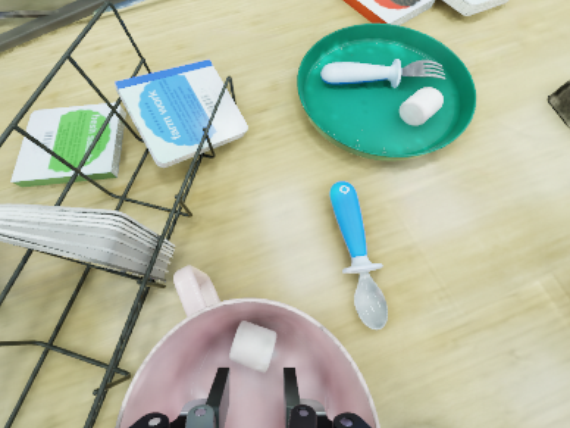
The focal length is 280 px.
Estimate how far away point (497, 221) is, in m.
0.26
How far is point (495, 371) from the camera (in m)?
0.21
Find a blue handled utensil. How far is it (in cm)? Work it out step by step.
Location: (363, 300)
Edge pixels: (346, 182), (372, 329)
Size in the image = √((372 - 346)² + (329 - 182)²) = 149 px
Physical size ≈ 12.2 cm
Distance from the camera = focal length · physical size / size in the image = 280 · 12.2 / 149 = 22.9 cm
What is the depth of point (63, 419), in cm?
20.9
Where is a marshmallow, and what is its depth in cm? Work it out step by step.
Location: (250, 341)
Edge pixels: (233, 340), (272, 352)
Size in the image = √((272 - 233)² + (352 - 340)²) = 41 px
Physical size ≈ 2.8 cm
Distance from the camera = focal length · physical size / size in the image = 280 · 2.8 / 41 = 19.1 cm
